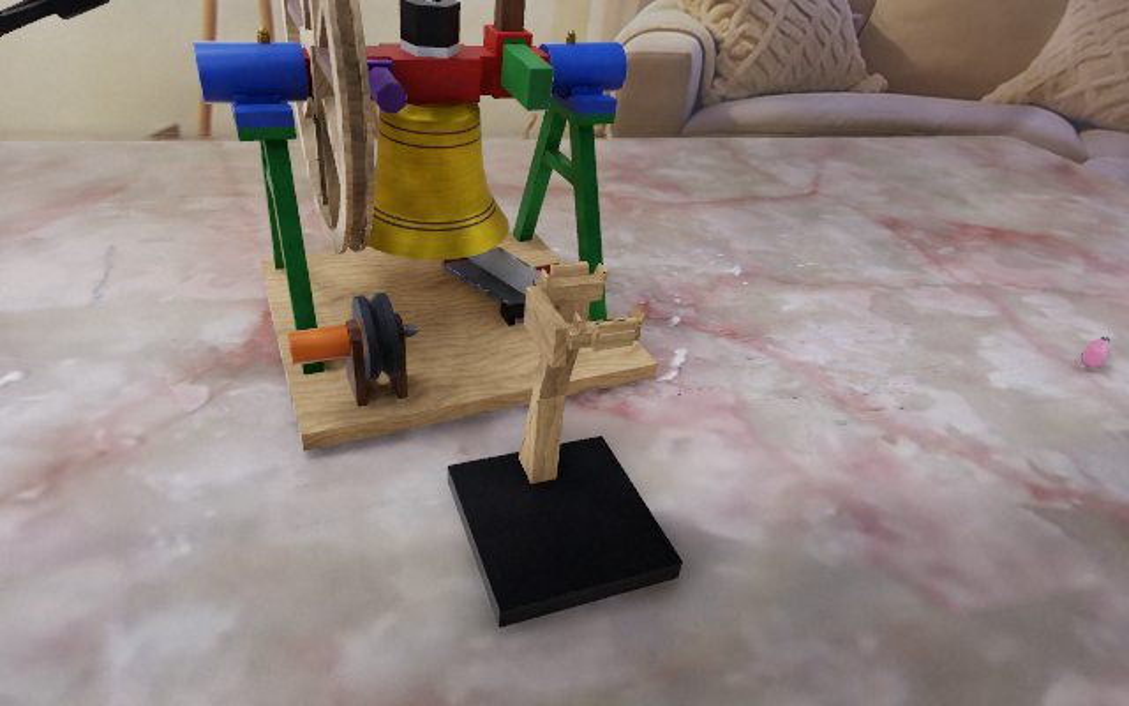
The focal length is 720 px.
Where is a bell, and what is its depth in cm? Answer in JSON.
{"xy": [417, 143], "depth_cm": 36.9}
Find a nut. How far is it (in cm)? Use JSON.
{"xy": [429, 18], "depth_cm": 34.7}
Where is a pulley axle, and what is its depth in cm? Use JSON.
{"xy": [325, 345], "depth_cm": 32.2}
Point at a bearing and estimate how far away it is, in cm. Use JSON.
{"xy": [590, 64], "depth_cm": 39.5}
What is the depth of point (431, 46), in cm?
35.5
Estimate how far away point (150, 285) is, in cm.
44.7
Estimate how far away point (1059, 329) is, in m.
0.50
